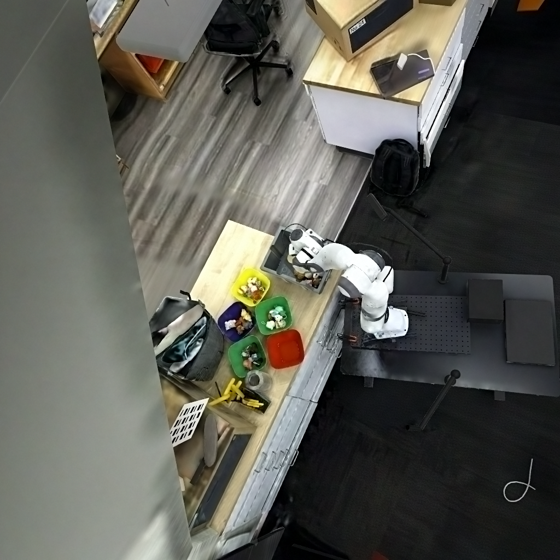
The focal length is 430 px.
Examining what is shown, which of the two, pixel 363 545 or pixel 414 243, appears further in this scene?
pixel 414 243

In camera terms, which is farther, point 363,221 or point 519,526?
point 363,221

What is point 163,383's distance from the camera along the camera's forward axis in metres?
2.138

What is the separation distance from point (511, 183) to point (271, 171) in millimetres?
1908

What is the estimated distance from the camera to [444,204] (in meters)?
3.272

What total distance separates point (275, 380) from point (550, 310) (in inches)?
56.45

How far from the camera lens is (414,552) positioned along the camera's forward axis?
8.705 ft

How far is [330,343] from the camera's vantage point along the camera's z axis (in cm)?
275.9

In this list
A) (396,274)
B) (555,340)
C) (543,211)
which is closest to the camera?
(555,340)

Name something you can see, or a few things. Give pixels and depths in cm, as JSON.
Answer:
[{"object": "rucksack", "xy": [400, 159], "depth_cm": 305.1}, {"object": "closed laptop", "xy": [523, 317], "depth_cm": 216.2}, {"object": "drawer", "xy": [257, 498], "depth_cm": 253.3}]

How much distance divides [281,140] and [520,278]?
240.9cm

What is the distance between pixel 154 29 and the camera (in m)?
1.209

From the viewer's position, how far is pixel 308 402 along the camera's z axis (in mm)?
2814

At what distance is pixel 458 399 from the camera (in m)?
2.842

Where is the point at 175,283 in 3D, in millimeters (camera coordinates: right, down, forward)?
(-910, 31, 3738)

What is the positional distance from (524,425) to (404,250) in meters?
1.391

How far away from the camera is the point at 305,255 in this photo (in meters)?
2.046

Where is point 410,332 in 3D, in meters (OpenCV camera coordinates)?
(0.698, 0.279, 2.300)
